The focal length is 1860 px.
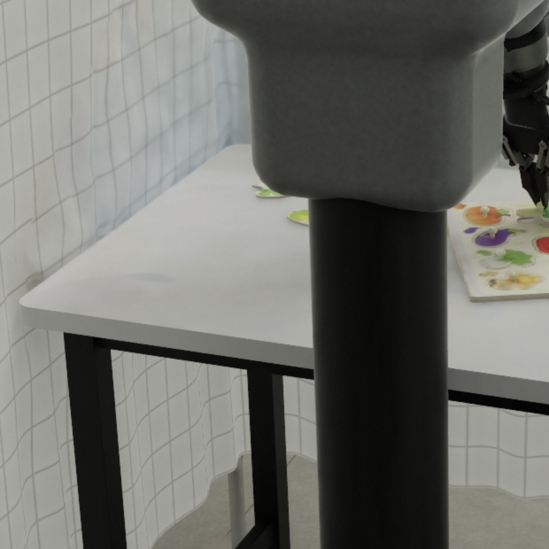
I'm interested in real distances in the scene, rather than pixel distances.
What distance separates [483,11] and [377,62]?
11.5cm

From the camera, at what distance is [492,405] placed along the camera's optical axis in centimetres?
197.4

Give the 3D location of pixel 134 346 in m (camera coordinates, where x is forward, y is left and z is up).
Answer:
(2.136, 0.162, -0.083)

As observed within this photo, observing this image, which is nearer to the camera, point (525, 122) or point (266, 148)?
point (266, 148)

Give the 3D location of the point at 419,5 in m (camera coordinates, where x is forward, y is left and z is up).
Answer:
(1.537, -0.120, 0.223)

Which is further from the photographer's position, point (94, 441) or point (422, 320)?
point (94, 441)

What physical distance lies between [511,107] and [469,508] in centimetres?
113.0

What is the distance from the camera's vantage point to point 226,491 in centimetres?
322.0

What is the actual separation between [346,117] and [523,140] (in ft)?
2.04

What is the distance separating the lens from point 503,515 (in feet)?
10.18

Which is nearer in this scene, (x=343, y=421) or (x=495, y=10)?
(x=495, y=10)

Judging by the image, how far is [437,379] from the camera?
5.777 feet

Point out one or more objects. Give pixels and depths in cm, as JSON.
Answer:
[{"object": "wooden vegetable puzzle board", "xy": [483, 291], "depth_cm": 208.2}]

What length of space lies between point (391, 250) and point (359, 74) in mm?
171

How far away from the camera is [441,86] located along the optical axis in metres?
1.59

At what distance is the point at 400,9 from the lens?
1.54 metres

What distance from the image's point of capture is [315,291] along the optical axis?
68.64 inches

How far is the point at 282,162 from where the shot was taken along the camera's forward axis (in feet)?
5.49
